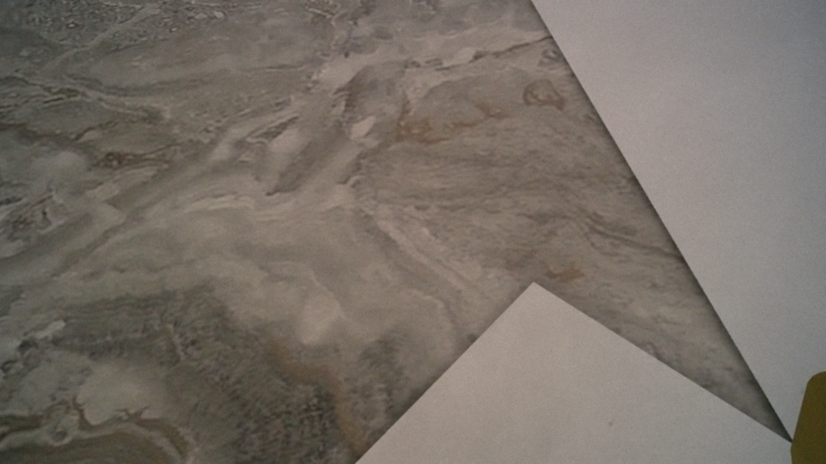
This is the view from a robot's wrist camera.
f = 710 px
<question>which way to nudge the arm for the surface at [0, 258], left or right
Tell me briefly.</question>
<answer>The surface at [0, 258]? left.</answer>
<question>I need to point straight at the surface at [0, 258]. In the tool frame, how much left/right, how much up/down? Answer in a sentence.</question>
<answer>Go 117 mm left and 38 mm down.</answer>
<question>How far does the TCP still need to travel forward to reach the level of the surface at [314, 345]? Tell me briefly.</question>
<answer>88 mm forward.</answer>
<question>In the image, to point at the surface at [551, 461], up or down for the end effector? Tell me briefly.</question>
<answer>Down, toward the surface at [551, 461].</answer>
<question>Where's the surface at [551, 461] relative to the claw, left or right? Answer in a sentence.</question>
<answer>Pretty sure it's right.</answer>
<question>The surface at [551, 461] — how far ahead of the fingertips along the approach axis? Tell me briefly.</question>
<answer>About 56 mm, forward only.</answer>
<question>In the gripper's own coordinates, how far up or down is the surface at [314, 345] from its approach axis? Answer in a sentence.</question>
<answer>You'd move 46 mm down.</answer>
